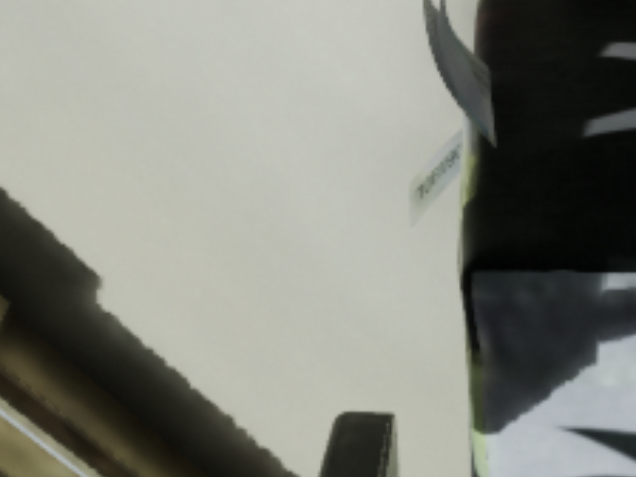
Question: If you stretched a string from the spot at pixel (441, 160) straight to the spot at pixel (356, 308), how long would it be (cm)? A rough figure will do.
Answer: 7 centimeters

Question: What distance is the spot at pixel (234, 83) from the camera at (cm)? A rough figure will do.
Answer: 24 centimeters

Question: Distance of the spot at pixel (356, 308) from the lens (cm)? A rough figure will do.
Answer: 26 centimeters

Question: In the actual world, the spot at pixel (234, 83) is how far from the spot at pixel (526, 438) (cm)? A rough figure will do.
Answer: 9 centimeters

